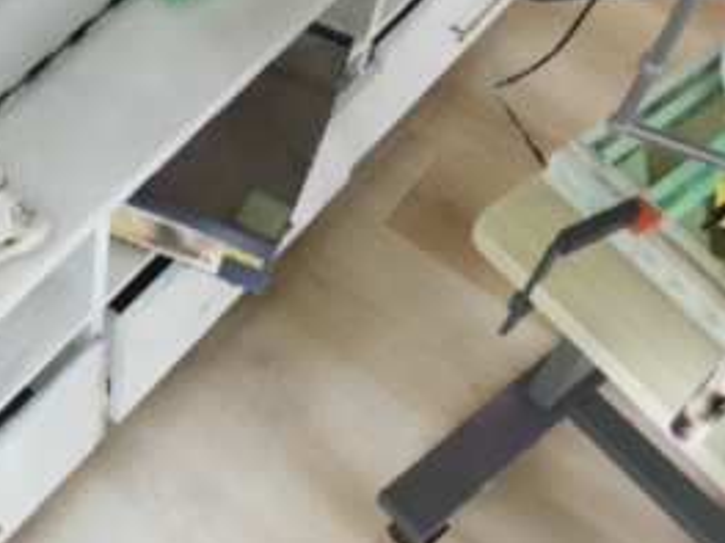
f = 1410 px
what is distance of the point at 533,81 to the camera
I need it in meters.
2.36
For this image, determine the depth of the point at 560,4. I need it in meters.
2.46
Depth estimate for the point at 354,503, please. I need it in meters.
1.92
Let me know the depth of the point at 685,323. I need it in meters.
1.28
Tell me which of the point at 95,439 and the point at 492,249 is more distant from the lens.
point at 95,439
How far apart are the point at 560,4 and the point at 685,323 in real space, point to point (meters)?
1.29
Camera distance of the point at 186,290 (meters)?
1.67
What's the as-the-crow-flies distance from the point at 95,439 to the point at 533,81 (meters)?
1.02
